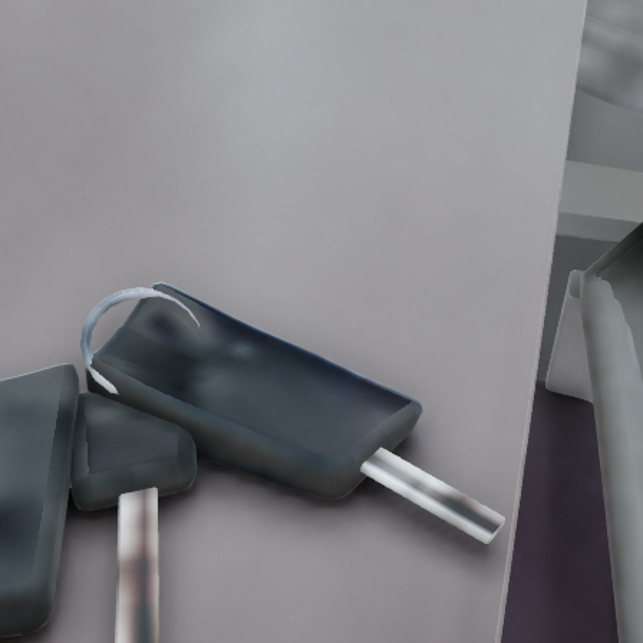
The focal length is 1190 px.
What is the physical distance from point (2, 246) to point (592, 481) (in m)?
0.42

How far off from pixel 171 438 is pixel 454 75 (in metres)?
0.19

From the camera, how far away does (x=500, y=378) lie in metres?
0.26

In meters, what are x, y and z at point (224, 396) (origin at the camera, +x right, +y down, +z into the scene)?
(-0.019, 0.014, 0.228)

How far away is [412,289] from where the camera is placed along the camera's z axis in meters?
0.28

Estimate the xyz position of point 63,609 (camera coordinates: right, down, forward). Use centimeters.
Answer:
(-4.4, 4.9, 20.1)

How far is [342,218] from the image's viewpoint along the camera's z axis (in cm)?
30.1

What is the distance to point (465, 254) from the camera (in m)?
0.29

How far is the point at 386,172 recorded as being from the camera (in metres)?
0.32

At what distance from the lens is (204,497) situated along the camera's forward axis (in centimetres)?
22.3

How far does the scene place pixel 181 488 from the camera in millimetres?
221

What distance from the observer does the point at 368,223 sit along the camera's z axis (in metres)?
0.30

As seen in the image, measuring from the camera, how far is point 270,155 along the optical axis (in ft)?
1.06

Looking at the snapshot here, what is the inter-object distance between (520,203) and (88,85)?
0.431 feet

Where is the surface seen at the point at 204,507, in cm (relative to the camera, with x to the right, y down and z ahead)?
(-2.2, 3.5, 22.1)
